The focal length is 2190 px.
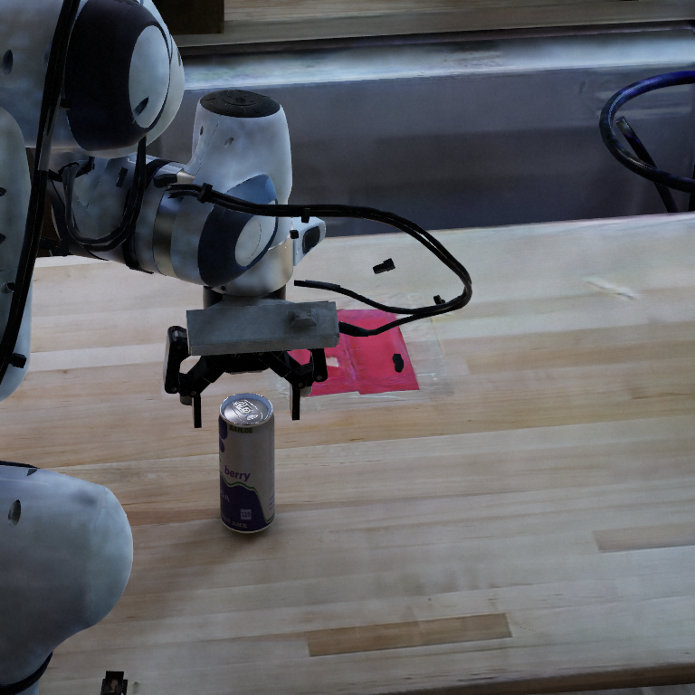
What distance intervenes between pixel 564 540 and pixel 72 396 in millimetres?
544

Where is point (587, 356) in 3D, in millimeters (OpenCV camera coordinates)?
(260, 9, 2366)

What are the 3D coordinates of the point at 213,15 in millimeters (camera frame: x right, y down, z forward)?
(-181, -447, 2950)

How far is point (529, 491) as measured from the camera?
2.176m

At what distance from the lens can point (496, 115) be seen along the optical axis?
308.7 centimetres

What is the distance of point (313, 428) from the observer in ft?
7.393

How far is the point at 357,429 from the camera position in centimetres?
225.4

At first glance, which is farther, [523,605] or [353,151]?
[353,151]

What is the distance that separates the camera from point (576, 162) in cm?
315.3

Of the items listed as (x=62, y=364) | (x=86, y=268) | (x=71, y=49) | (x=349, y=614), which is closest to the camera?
(x=71, y=49)

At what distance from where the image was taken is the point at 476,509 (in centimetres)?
215.3

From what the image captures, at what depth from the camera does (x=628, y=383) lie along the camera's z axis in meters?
2.327

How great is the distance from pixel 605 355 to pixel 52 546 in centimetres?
107.4

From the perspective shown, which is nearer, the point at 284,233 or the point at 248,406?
the point at 284,233

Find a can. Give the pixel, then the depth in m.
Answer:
(256, 438), 2.045 m

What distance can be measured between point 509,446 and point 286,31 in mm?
987

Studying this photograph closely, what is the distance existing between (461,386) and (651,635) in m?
0.412

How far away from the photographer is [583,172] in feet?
10.382
